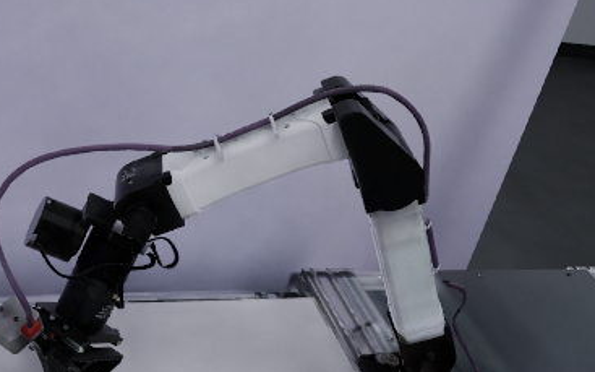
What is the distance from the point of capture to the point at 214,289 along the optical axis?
122.2cm

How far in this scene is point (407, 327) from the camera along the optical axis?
3.005ft

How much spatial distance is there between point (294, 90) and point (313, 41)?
0.233 feet

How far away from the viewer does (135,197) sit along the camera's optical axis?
2.534ft

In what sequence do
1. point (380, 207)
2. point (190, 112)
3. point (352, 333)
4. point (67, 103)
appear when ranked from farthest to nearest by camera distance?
point (352, 333) → point (190, 112) → point (67, 103) → point (380, 207)

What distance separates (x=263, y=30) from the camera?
1.025 metres

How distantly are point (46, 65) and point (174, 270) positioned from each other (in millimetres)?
374

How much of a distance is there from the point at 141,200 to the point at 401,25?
488 millimetres

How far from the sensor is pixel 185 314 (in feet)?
3.609

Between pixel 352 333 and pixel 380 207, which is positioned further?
pixel 352 333

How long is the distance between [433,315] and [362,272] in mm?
377

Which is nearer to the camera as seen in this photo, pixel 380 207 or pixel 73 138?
pixel 380 207

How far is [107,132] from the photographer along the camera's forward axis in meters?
1.021

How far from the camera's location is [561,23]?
118.5 centimetres

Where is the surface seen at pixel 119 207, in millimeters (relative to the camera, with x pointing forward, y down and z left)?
(775, 21, 177)

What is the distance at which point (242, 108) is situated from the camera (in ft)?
3.520

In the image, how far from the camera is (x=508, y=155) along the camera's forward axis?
1.283 meters

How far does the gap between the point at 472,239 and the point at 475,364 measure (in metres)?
0.308

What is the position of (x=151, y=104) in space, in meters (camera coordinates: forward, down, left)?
(1.023, -0.105, 0.190)

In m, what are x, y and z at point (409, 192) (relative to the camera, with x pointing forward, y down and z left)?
(0.804, 0.007, -0.111)

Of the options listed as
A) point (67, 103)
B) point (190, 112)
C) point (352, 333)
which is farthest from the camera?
point (352, 333)

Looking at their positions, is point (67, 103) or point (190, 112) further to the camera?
point (190, 112)

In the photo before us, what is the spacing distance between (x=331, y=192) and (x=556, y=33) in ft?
1.297
